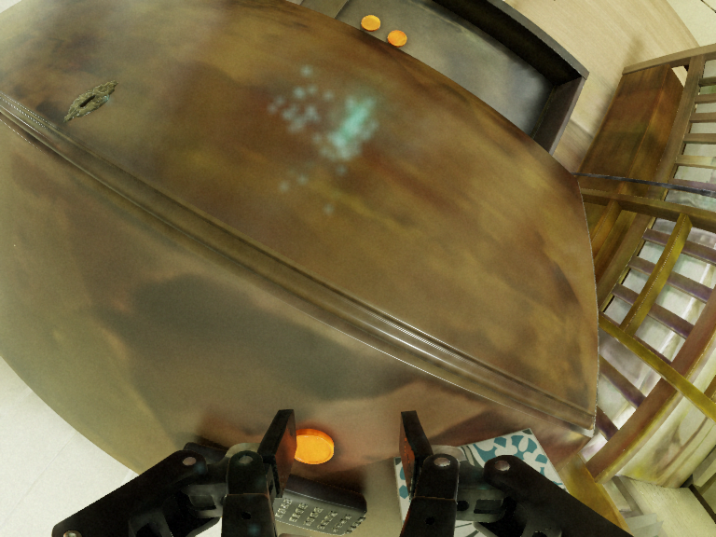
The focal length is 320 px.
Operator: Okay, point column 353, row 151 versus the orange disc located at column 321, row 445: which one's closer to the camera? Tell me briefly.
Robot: The orange disc located at column 321, row 445 is closer to the camera.
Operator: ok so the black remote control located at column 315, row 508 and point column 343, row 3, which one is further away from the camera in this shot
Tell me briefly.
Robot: Looks like point column 343, row 3.
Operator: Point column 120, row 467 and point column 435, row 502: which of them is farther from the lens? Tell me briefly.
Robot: Point column 120, row 467 is the more distant one.
